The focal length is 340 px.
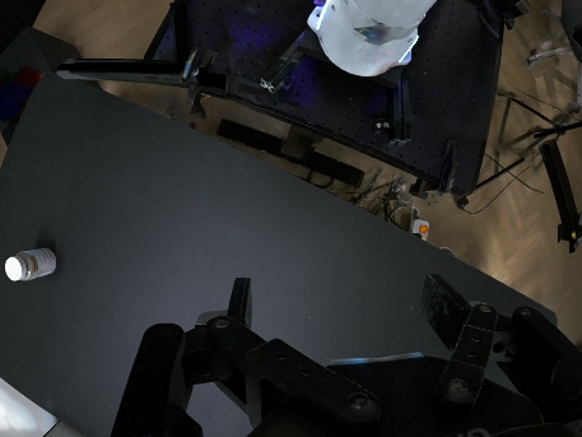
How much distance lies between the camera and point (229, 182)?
553 mm

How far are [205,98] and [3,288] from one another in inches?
22.83

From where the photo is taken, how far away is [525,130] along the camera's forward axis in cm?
140.0

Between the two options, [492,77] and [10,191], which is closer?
[10,191]

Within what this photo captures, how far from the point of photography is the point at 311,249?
1.863 ft

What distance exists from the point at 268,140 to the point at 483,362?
4.034 feet

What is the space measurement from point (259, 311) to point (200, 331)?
464mm

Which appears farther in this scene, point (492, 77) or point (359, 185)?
point (359, 185)

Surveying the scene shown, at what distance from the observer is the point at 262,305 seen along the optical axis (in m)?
0.562

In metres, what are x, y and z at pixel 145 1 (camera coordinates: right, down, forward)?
(-0.653, -0.988, 1.223)

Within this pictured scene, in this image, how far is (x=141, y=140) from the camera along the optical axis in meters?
0.538

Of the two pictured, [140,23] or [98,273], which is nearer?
[98,273]

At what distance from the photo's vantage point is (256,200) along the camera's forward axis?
0.558 meters

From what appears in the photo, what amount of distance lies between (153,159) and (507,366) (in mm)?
562

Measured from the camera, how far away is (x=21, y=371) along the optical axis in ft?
1.700

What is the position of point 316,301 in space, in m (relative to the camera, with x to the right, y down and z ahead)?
(0.044, 0.142, 0.570)

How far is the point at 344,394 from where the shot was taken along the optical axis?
72 mm

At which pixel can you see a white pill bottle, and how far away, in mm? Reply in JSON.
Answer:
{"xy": [36, 257], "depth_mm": 462}
